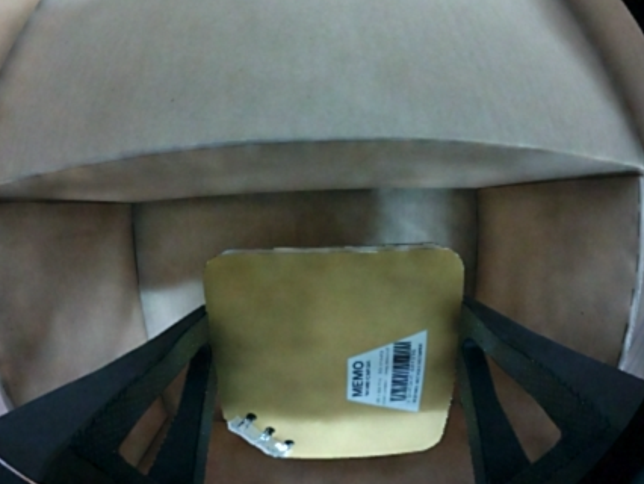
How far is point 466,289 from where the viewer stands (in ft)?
0.51

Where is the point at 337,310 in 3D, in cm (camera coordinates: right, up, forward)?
(0.5, -2.0, 9.0)

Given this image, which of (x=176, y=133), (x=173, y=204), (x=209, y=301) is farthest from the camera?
(x=173, y=204)

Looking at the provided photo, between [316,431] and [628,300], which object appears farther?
[316,431]

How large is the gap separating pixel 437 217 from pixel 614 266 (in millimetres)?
92

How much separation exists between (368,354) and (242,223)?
8.6 centimetres

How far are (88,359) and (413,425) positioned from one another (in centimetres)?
12.8

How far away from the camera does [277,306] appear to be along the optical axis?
0.09 meters

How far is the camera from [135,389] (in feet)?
0.16

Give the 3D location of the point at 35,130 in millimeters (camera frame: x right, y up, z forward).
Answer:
(-64, 25, 45)

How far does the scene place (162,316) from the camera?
0.15m

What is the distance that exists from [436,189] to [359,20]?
0.359 feet

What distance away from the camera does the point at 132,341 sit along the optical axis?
0.13m

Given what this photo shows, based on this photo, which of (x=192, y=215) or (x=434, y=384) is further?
(x=192, y=215)

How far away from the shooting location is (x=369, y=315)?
90mm

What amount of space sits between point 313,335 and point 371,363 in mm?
20

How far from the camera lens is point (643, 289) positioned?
0.17 meters

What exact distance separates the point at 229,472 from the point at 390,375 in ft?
0.32

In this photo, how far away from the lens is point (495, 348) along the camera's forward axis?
0.07 meters

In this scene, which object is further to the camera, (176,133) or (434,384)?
(434,384)

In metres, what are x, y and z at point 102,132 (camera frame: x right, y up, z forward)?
(-0.041, 0.020, 0.045)

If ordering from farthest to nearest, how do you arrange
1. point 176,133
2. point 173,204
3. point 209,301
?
point 173,204
point 209,301
point 176,133

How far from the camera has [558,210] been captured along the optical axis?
8.9 centimetres
